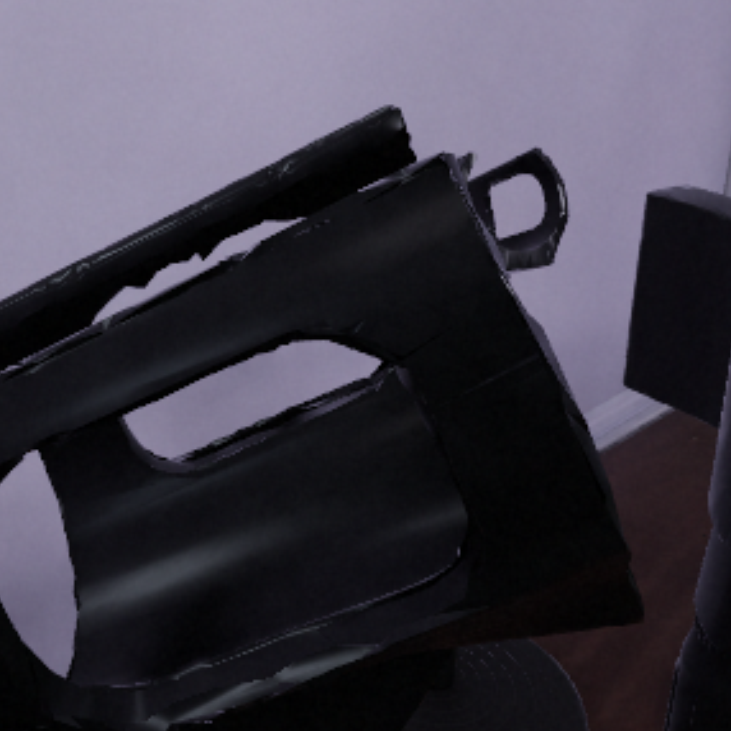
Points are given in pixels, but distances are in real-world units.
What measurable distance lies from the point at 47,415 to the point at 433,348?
2.2 cm

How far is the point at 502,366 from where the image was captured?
0.05 meters

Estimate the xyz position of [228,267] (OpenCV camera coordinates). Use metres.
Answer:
(-0.008, -0.006, 0.052)

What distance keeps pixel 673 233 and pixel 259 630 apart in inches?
5.44

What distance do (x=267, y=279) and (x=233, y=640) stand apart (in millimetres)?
35

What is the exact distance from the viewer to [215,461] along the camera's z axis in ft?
0.28

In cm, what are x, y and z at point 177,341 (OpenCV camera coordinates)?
(-1.1, -0.1, 5.1)

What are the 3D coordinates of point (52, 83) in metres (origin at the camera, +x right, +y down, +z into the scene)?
(-0.104, -0.094, 0.291)

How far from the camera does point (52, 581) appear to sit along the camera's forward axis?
0.35 metres

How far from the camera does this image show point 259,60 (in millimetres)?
356

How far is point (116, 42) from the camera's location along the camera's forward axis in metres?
0.30

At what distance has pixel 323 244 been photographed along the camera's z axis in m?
0.05

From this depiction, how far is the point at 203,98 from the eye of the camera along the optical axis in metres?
0.34

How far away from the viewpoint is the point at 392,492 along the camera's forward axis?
8.1 cm

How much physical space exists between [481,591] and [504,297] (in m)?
0.02

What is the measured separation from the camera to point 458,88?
18.03 inches
